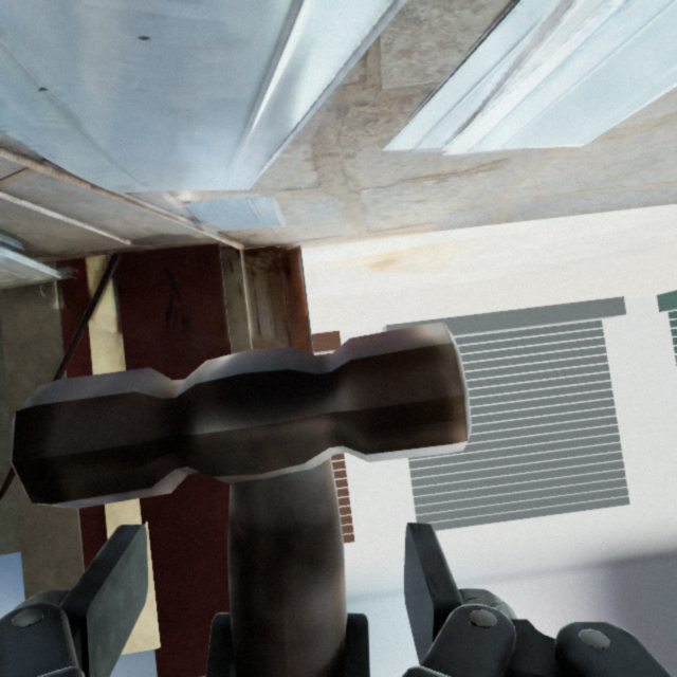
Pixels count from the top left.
Distance from the long metal panel at (600,90) to the long thin brown rod at (31,163) in centimeters? Roughly is fine. Just the number.
Answer:
94
Distance from the flat metal panel at (231,217) to the club hammer at (401,406) in centimeters? Roughly is fine. Just the number.
Answer:
139
Distance from the spot at pixel (284,32) to the spot at pixel (132,201) in centimeters? Roughly is fine. Just the number.
Answer:
99
Distance from the spot at pixel (122,216) to the spot at pixel (196,625) in centimeters? Roughly is fine. Just the number.
Answer:
112
Distance from the spot at pixel (164,652) to the spot at pixel (399,339) in centimeters? Roughly is fine. Just the number.
Answer:
178
distance from camera to the long metal panel at (600,90) in centimeters? Roughly is fine. Just the number.
Answer:
96
